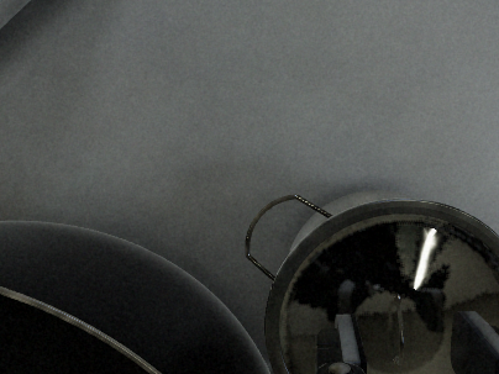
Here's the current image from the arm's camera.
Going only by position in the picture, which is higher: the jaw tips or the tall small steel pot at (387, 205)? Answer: the tall small steel pot at (387, 205)
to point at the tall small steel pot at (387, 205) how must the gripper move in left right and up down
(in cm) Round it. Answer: 1 cm left / 4 cm up
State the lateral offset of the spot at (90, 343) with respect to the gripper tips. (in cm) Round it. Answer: 15 cm left
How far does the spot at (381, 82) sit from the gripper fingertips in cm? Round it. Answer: 12 cm
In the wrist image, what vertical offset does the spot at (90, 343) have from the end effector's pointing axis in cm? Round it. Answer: 4 cm down
